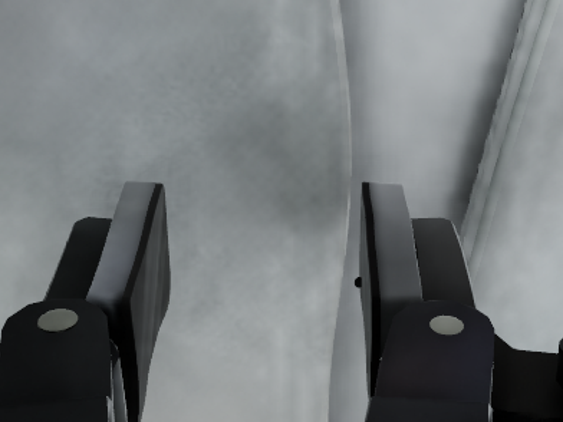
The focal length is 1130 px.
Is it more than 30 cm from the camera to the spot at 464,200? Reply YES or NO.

NO.

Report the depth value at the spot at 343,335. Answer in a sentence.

It's 20.7 cm away.

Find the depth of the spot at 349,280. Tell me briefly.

Looks like 20.2 cm.

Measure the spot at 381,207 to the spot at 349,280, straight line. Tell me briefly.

About 4.2 cm, straight-line.

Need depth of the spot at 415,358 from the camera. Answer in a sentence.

The spot at 415,358 sits about 12.7 cm away.

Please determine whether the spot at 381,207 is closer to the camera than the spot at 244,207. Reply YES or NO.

YES.

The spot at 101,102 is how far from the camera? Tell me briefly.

18.2 cm, roughly.

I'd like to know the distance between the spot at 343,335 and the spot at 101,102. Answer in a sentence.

I'd say 6.2 cm.

